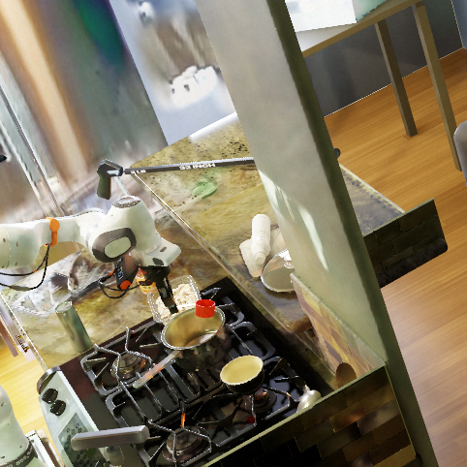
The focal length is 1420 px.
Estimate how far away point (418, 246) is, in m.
3.804
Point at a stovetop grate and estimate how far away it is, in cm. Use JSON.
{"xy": [212, 403], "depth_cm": 372.0}
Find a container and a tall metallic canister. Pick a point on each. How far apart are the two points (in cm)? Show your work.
Container: at (211, 333), depth: about 393.0 cm
Tall metallic canister: at (76, 326), depth: about 408.4 cm
Offset in the image plane: about 41.3 cm
Depth offset = 408.4 - 393.0 = 15.4 cm
Straight-line distance = sqrt(offset in the image plane^2 + depth offset^2) = sqrt(41.3^2 + 15.4^2) = 44.1 cm
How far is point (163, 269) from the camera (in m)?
3.666
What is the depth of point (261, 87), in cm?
305.6
